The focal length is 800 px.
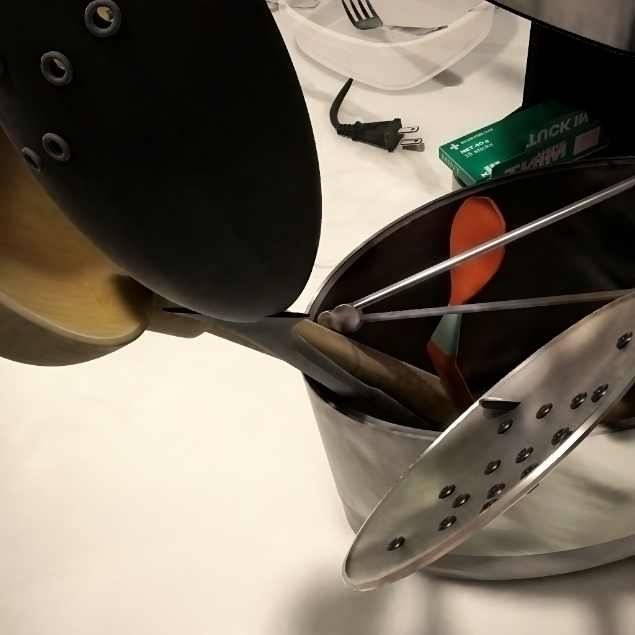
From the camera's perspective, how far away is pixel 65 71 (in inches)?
4.94

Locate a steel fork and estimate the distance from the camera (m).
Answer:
(376, 24), 0.691 m

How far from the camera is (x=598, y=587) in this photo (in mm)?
370

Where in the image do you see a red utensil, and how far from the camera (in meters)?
(457,386), 0.362 meters

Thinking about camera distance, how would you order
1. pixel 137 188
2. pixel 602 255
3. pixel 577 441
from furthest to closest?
pixel 602 255 → pixel 137 188 → pixel 577 441

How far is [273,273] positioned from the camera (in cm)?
17.2

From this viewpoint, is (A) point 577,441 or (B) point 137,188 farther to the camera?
(B) point 137,188

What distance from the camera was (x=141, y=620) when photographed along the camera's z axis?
15.11 inches

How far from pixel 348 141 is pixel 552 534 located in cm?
36.0

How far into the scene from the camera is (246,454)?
0.437m

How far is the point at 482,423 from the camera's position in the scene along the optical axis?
0.607 ft

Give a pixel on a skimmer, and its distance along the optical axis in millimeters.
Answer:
[444,494], 167 millimeters

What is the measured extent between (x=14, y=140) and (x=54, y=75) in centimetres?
2.7

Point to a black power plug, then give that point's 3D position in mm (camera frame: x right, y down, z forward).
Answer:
(390, 132), at (54, -135, 580)

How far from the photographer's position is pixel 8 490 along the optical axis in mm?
439

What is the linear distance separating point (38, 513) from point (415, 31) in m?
0.441

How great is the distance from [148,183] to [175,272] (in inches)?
1.05

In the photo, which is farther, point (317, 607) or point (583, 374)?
point (317, 607)

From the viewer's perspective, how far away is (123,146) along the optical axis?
135 millimetres

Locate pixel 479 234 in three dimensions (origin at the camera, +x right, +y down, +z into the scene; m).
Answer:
(0.067, -0.035, 0.333)

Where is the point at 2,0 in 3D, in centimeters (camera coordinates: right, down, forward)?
(-4.9, -4.9, 12.3)
